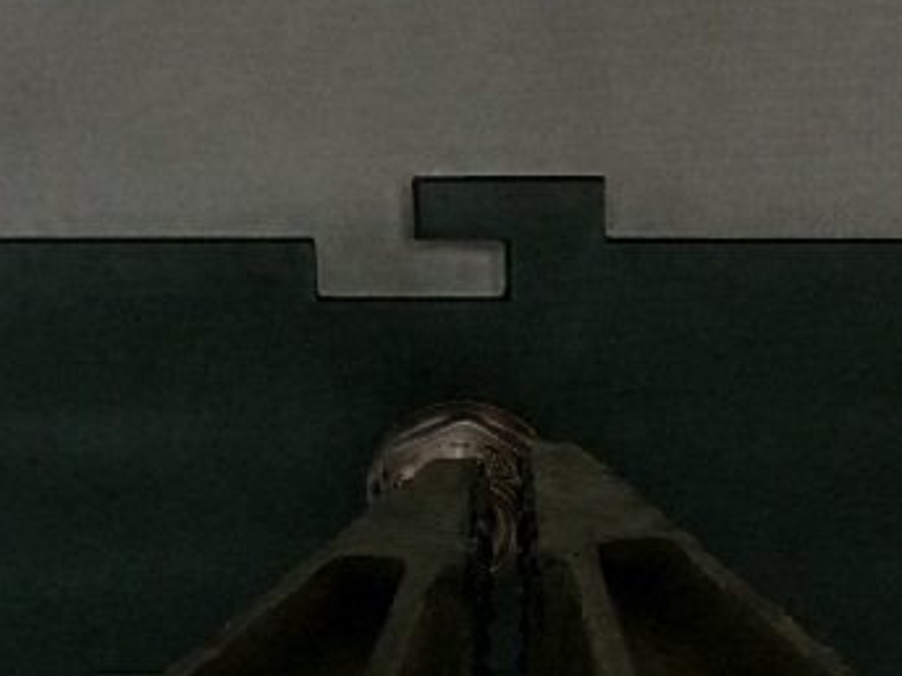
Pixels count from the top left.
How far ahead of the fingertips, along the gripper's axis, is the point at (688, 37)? Estimated 1.3 in.
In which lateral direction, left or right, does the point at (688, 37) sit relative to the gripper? Hmm, right.
